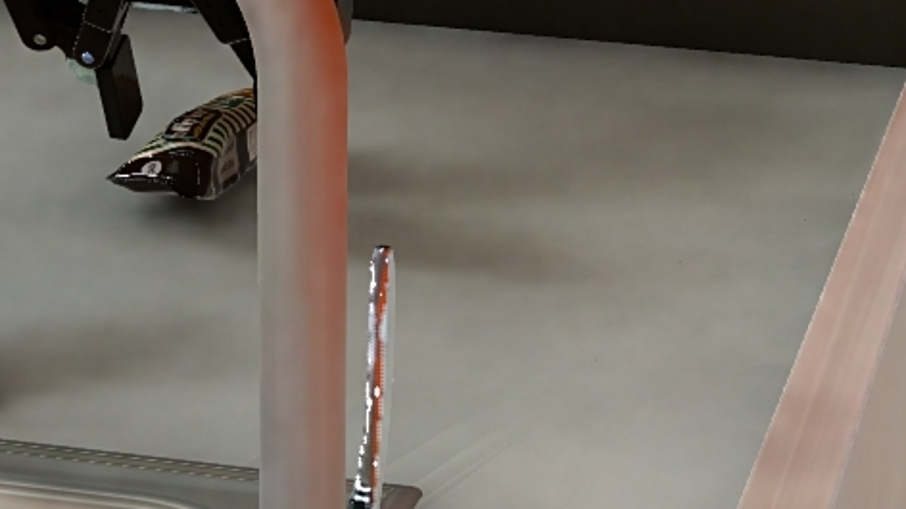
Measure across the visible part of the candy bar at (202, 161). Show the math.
Actual size ~ 3.3 cm
Endpoints: (169, 123), (226, 189)
Apparent size = sqrt((226 - 169)**2 + (189 - 123)**2) = 87 px
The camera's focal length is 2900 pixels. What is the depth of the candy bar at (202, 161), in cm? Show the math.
Depth = focal length * actual size / apparent size = 2900 * 3.3 / 87 = 110.0 cm
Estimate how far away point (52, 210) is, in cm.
109.4
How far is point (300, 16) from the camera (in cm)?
56.1
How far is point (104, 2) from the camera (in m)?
1.07
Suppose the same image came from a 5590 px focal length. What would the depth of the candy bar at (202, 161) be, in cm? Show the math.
Depth = focal length * actual size / apparent size = 5590 * 3.3 / 87 = 212.0 cm
